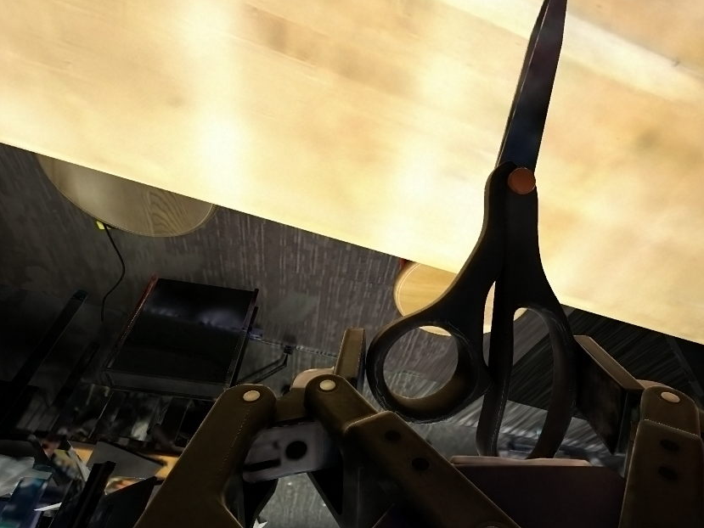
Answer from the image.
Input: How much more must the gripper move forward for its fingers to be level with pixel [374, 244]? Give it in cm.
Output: 32 centimetres.
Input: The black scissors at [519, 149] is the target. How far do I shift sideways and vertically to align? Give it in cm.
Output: Right: 2 centimetres, up: 7 centimetres.
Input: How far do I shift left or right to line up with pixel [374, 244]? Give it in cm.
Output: Left: 4 centimetres.
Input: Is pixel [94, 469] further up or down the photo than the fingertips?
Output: Down.
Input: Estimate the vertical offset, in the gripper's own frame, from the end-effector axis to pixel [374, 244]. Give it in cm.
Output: Down: 4 centimetres.
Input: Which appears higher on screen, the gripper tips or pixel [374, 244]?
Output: Pixel [374, 244].
